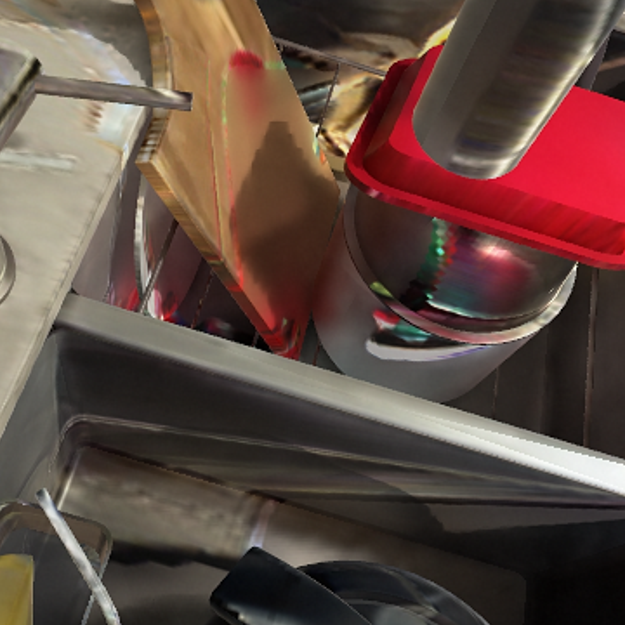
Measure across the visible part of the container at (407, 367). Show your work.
Real size ≈ 16.3 cm
Edge pixels: (318, 272), (481, 380)
Size in pixels = √((481 - 318)² + (380 - 272)²) = 196 px
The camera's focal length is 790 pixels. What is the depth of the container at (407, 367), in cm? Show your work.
Depth = focal length · real size / size in pixels = 790 · 16.3 / 196 = 65.7 cm
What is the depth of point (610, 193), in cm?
49.5
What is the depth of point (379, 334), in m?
0.610
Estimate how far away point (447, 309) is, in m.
0.558
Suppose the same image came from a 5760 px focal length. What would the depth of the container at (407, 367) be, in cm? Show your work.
Depth = focal length · real size / size in pixels = 5760 · 16.3 / 196 = 479.0 cm
